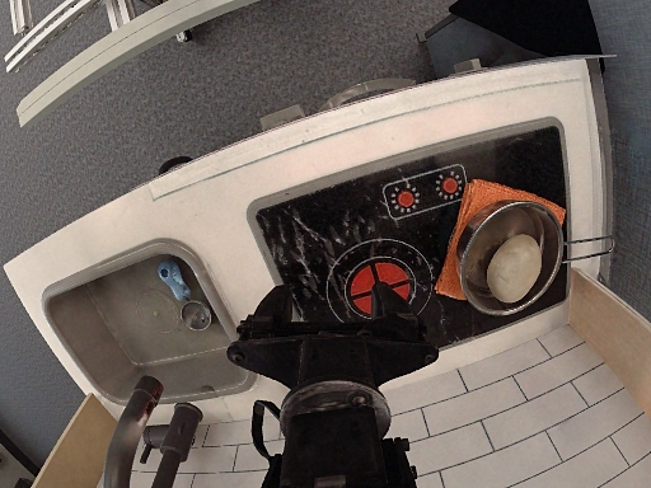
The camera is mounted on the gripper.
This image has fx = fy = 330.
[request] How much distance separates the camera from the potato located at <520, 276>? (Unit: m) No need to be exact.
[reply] I'd estimate 0.23 metres.
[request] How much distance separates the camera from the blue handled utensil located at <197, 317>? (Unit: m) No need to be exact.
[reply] I'd estimate 0.36 metres.
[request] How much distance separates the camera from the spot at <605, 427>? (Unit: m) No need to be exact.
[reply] I'd estimate 0.18 metres.
